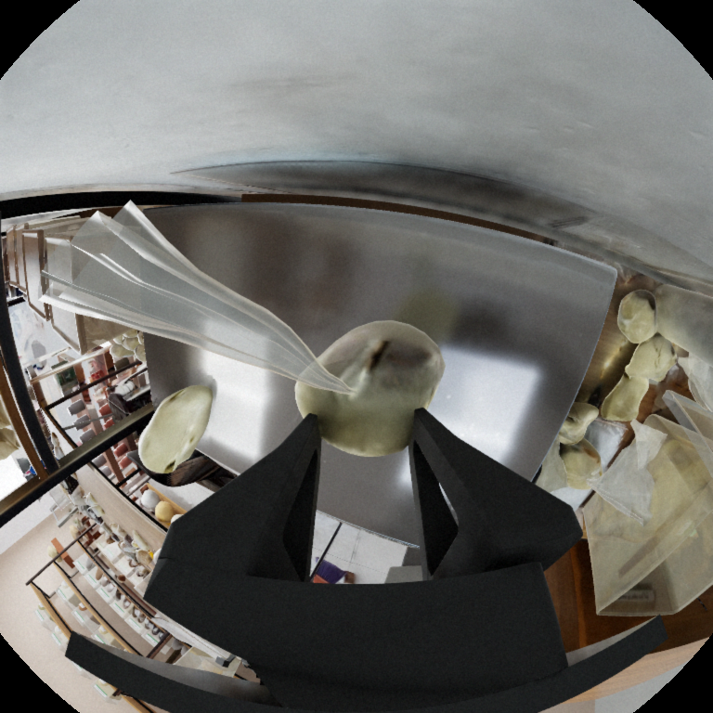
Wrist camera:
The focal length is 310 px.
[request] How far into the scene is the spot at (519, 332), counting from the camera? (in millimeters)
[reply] 155 millimeters.
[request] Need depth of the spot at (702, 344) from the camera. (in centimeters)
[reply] 15.4 centimeters.
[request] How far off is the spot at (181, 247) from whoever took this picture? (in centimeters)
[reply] 21.9 centimeters.
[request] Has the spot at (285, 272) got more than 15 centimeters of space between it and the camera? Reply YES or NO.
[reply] YES.
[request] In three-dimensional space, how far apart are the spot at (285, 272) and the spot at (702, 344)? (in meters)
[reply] 0.363 meters.
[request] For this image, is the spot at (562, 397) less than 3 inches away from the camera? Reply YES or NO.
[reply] NO.
